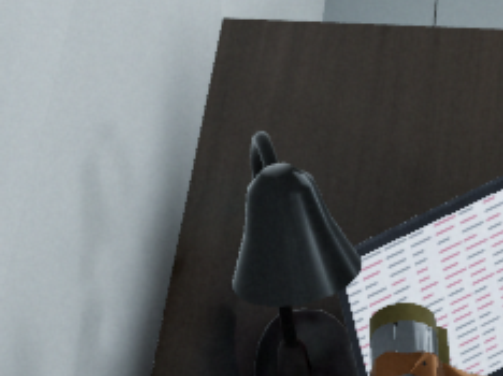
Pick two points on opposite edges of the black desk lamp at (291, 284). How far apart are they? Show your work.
Real size ≈ 8.5 cm
Edges: (232, 286), (348, 284)
Size in the image = √((348 - 232)² + (286 - 284)²) = 116 px
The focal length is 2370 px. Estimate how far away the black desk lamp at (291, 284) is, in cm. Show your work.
Depth = focal length · real size / size in the image = 2370 · 8.5 / 116 = 173.7 cm
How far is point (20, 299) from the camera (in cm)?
161.1
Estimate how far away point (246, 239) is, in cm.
170.7
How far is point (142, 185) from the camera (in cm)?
200.8
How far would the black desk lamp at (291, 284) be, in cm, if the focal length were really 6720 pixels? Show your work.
Depth = focal length · real size / size in the image = 6720 · 8.5 / 116 = 492.4 cm
